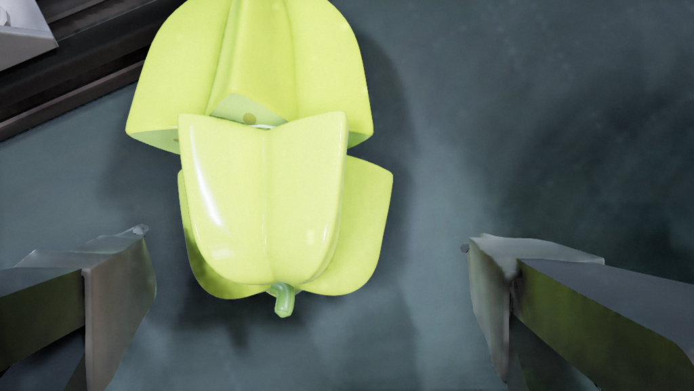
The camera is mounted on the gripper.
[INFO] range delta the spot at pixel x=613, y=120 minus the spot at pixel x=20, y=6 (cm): 2.9
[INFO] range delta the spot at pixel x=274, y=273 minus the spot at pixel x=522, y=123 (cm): -5.4
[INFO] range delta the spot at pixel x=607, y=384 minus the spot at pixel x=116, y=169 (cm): -9.6
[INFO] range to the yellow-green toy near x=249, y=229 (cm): 12.6
